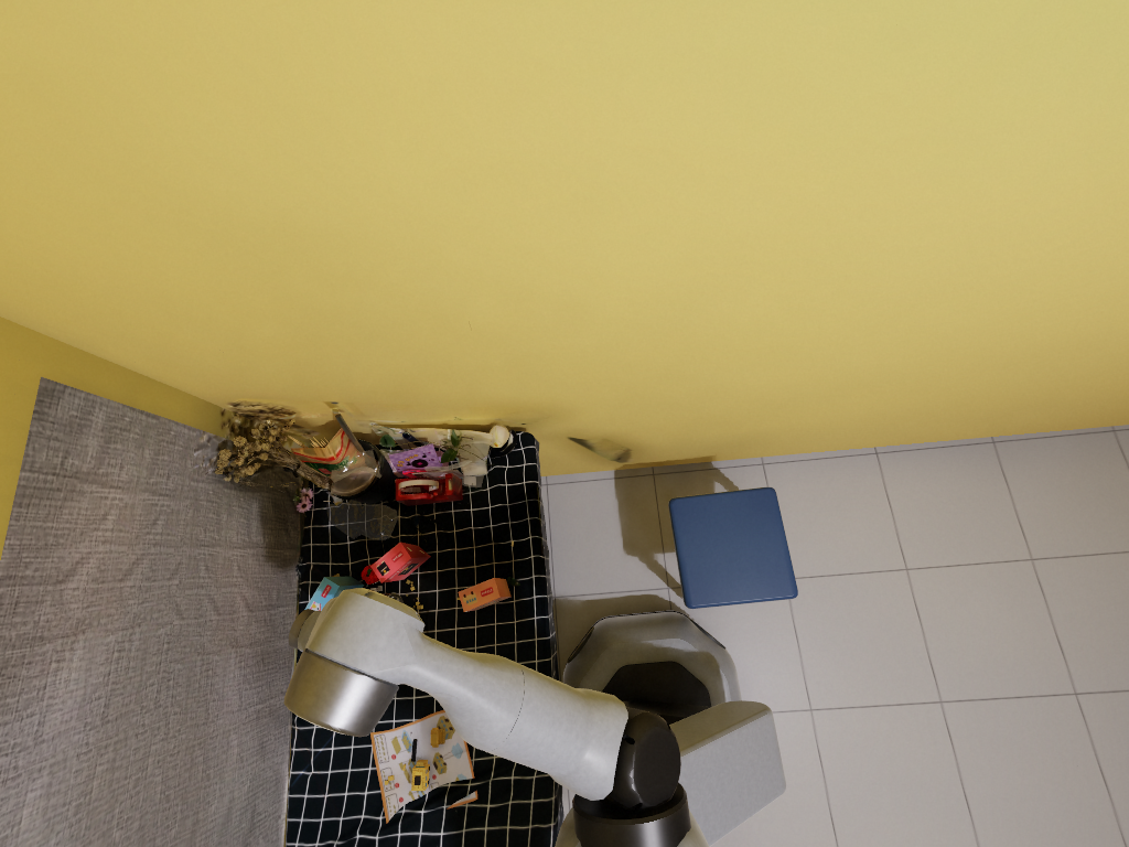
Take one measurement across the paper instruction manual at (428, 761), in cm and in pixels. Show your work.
Real size ≈ 19.6 cm
Opposite edges: (378, 778), (468, 748)
Size in the image = √((468 - 378)² + (778 - 748)²) = 95 px
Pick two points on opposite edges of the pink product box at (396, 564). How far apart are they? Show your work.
Real size ≈ 11.2 cm
Opposite edges: (379, 579), (418, 547)
Size in the image = √((418 - 379)² + (579 - 547)²) = 50 px
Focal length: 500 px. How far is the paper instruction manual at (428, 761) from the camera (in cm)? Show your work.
Depth = focal length · real size / size in the image = 500 · 19.6 / 95 = 103.2 cm
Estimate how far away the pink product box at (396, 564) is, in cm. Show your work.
Depth = focal length · real size / size in the image = 500 · 11.2 / 50 = 112.0 cm
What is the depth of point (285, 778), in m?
1.053
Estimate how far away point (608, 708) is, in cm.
57.5
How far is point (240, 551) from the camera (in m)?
0.993
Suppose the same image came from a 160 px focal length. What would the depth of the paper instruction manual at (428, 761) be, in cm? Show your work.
Depth = focal length · real size / size in the image = 160 · 19.6 / 95 = 33.0 cm
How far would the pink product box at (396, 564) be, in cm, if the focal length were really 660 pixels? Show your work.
Depth = focal length · real size / size in the image = 660 · 11.2 / 50 = 147.8 cm
